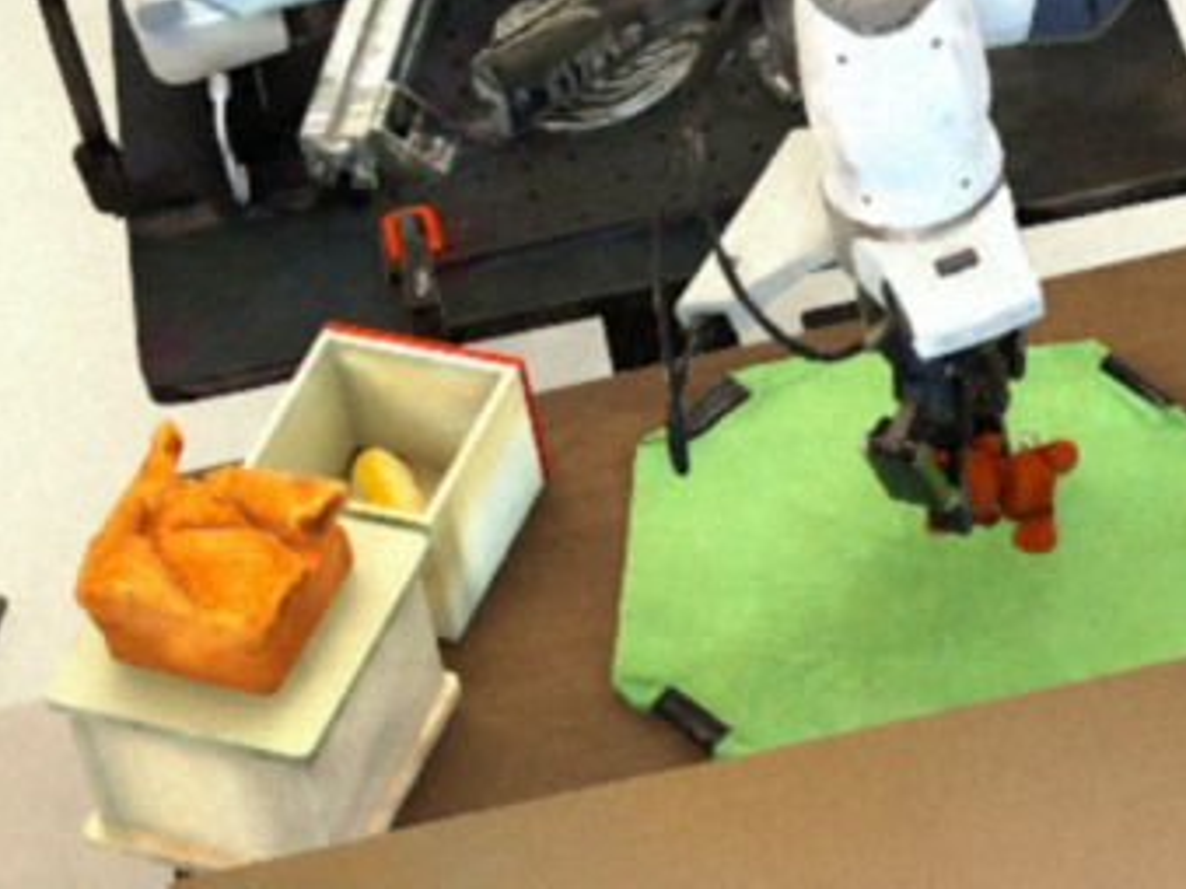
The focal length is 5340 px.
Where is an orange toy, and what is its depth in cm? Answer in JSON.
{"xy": [236, 596], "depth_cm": 255.7}
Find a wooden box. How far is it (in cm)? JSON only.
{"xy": [320, 747], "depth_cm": 255.9}
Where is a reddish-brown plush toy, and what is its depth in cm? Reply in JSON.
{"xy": [1033, 502], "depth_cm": 267.3}
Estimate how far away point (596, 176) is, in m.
2.963
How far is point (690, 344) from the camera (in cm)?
257.3
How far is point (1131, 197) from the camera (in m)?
2.907
